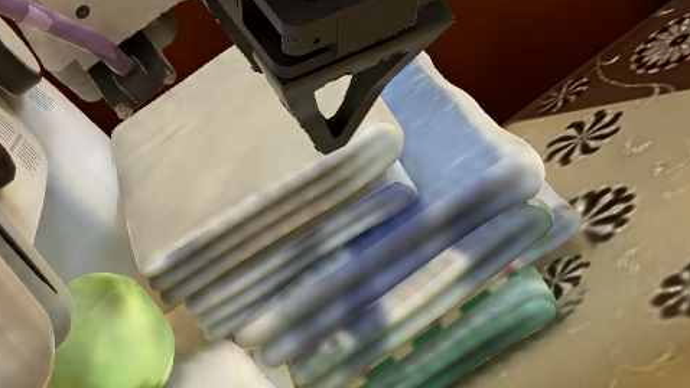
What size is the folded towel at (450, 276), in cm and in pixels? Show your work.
Real size ≈ 15.1 cm
Endpoints: (297, 385), (549, 207)
Size in the image = √((549 − 297)² + (385 − 207)²) = 309 px
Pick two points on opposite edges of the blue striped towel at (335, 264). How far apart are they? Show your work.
Real size ≈ 17.6 cm
Endpoints: (248, 352), (486, 114)
Size in the image = √((486 − 248)² + (352 − 114)²) = 337 px
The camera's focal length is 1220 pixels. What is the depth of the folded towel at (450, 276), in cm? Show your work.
Depth = focal length × real size ÷ size in the image = 1220 × 15.1 ÷ 309 = 59.6 cm
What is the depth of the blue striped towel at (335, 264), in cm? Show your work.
Depth = focal length × real size ÷ size in the image = 1220 × 17.6 ÷ 337 = 63.7 cm
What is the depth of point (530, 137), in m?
0.804
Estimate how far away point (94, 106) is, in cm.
83.5
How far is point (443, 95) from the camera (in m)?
0.697
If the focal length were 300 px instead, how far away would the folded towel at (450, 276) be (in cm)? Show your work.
Depth = focal length × real size ÷ size in the image = 300 × 15.1 ÷ 309 = 14.7 cm
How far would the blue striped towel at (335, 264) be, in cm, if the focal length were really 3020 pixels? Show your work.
Depth = focal length × real size ÷ size in the image = 3020 × 17.6 ÷ 337 = 157.7 cm
